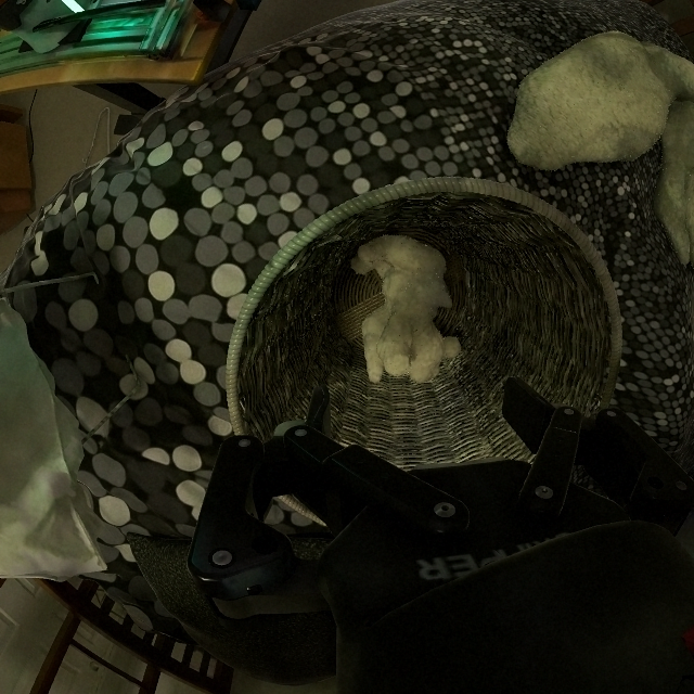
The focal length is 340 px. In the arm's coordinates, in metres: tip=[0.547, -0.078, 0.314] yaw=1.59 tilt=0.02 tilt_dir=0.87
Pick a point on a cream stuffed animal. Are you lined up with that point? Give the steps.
Cream stuffed animal: pixel (401, 269)
Where the gripper would land: (368, 292)
Error right in the image: about 0.033 m
Error up in the image: about 0.036 m
Image right, in the arm's axes = (cos(yaw), sin(yaw)) = (cos(1.59), sin(1.59)) = (-0.019, 1.000)
Image up, in the arm's axes = (-sin(yaw), cos(yaw)) = (-1.000, -0.019)
Move = error right * image right + error up * image up = 0.033 * (-0.019, 1.000) + 0.036 * (-1.000, -0.019) = (-0.037, 0.032) m
Target = tip + move = (0.547, -0.078) + (-0.037, 0.032) = (0.510, -0.046) m
Distance to move = sqrt((-0.037)^2 + 0.032^2) = 0.049 m
Lined up (within 0.02 m)? 0.049 >= 0.02, so no
